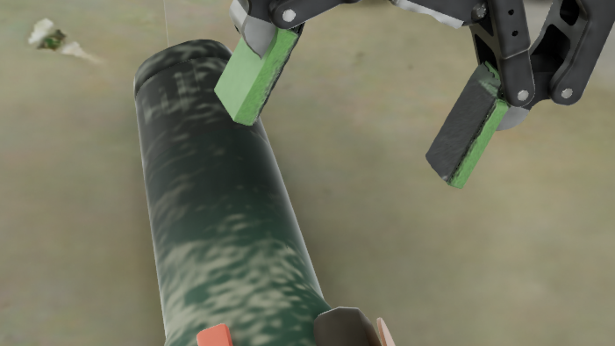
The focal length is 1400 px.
Taking depth into account, pixel <250, 198> and pixel <176, 267> are forty-two millimetres apart.
For pixel <159, 109> versus pixel <235, 284>, closer to the camera is pixel <235, 284>.
The Euclidean distance from pixel <232, 238> to pixel <235, 284> measures twenty-four millimetres.
The estimated distance from pixel <183, 212> to pixel <159, 109> is sixty-nine millimetres.
Pixel <232, 238> has a depth from the camera of five hundred forty-six millimetres.
In this image, the depth of pixel <154, 133> is roughly six hundred seven millimetres.
